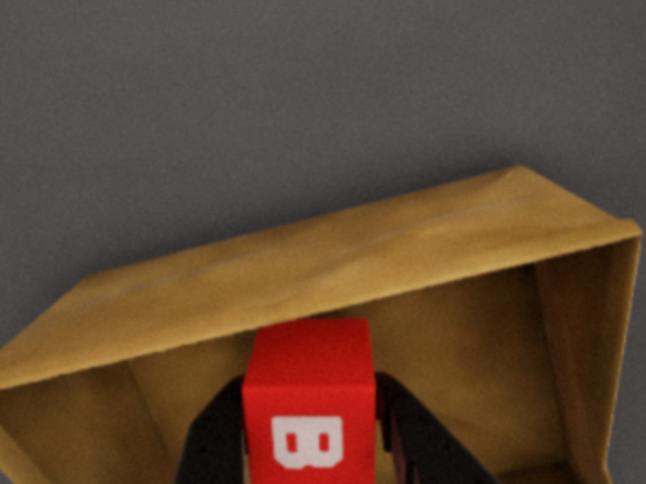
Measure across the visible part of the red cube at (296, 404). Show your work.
Physical size ≈ 2.9 cm
Opposite edges: (242, 404), (375, 404)
Size in pixels = 375 − 242 = 133 px
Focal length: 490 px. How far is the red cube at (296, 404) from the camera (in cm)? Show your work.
Distance = focal length × physical size / size in pixels = 490 × 2.9 / 133 = 10.7 cm
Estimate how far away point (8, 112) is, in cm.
13.0
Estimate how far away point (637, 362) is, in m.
0.148
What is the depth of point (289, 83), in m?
0.126
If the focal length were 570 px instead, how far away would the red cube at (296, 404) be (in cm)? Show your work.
Distance = focal length × physical size / size in pixels = 570 × 2.9 / 133 = 12.4 cm
